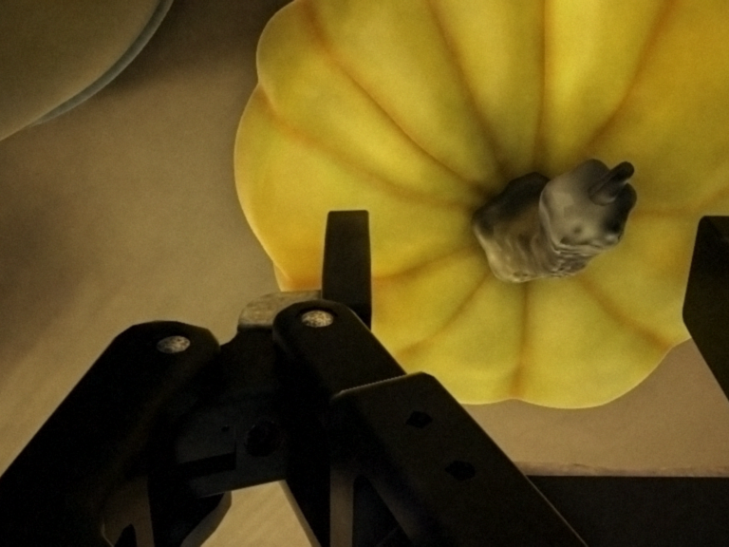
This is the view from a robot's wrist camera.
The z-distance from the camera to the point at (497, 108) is 179mm.
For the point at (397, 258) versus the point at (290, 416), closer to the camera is the point at (290, 416).
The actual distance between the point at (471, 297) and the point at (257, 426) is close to 91mm.
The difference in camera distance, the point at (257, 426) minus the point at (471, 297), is -82mm.
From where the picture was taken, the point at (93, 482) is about 92mm away.
